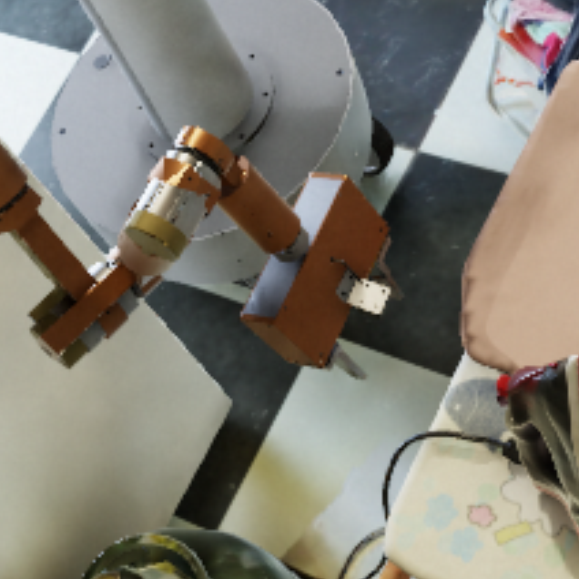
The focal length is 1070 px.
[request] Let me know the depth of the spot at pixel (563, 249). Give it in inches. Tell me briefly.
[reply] Roughly 42.0in from the viewpoint.
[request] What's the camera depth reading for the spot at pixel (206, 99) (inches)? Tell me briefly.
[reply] Maybe 68.9in.
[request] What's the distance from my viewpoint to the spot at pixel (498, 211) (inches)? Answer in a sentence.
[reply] I'd estimate 43.7in.
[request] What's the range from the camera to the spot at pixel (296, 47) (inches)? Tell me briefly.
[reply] Roughly 73.9in from the viewpoint.
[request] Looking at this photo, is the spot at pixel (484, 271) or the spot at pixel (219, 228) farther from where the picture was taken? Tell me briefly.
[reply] The spot at pixel (219, 228).
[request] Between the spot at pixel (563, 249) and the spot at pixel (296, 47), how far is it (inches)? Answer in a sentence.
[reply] That's roughly 36.4in.
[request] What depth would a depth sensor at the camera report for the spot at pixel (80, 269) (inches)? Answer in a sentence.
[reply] It's 44.5in away.
